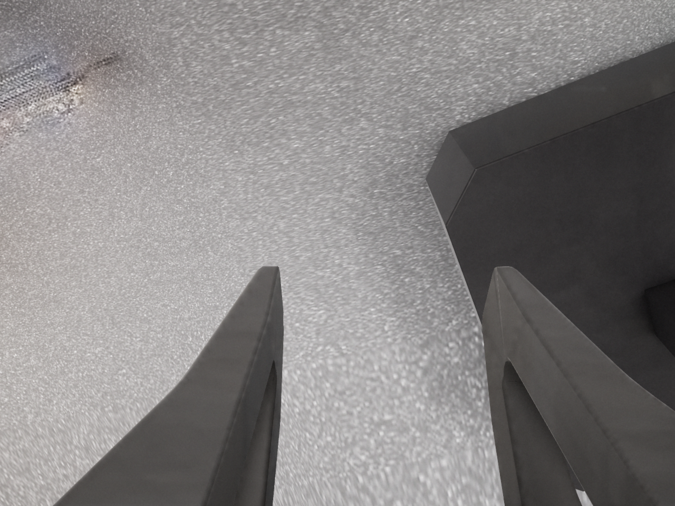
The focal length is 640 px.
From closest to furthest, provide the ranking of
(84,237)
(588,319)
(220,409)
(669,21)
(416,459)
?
(220,409)
(588,319)
(669,21)
(84,237)
(416,459)

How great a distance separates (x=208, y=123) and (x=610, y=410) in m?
1.040

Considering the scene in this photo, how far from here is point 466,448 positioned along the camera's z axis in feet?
4.382

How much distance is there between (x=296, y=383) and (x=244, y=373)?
1220 millimetres

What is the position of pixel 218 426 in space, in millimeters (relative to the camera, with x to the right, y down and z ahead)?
(-12, 17, 63)

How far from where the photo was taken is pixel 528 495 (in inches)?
3.54

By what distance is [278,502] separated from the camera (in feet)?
4.576

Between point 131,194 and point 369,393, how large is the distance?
595 millimetres

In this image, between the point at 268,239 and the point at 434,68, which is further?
the point at 268,239

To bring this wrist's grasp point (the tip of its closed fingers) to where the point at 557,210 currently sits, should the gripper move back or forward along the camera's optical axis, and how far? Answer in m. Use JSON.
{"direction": "forward", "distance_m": 0.750}

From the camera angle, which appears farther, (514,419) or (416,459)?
(416,459)

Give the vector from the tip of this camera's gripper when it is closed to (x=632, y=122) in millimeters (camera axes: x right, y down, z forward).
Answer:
(366, -173, 701)

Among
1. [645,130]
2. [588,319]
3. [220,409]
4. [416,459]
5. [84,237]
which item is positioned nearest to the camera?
[220,409]

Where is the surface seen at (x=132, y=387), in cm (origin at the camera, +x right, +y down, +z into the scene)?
(-40.9, 26.8, 126.8)

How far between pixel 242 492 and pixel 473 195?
2.591 ft

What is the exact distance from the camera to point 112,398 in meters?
1.279

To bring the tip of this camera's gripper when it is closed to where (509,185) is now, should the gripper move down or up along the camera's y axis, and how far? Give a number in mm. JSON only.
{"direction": "up", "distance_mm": 96}

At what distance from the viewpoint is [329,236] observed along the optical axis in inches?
44.71

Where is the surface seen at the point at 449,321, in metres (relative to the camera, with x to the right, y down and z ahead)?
(0.212, 0.131, 1.209)

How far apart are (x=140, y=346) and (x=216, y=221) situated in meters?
0.307

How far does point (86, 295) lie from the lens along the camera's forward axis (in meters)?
1.182

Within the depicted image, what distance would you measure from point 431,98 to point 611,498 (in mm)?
1020

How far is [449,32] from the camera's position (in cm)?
99.4

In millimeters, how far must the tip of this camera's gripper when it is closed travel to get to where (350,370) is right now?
1169

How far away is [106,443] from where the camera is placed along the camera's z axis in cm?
132.5

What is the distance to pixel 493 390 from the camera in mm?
102

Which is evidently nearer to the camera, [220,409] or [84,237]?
[220,409]
